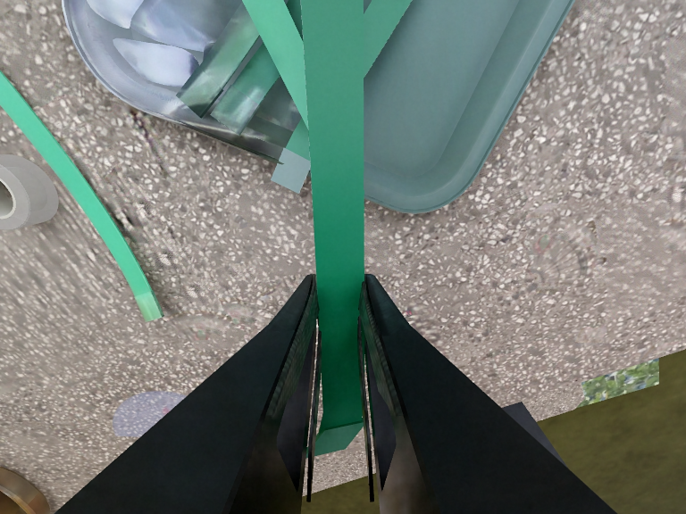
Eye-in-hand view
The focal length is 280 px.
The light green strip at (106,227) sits 17.8 cm from the camera.
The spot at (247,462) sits 3.6 cm from the camera.
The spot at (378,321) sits 6.9 cm from the camera.
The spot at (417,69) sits 14.8 cm from the camera.
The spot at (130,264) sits 18.2 cm from the camera.
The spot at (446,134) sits 16.0 cm from the camera.
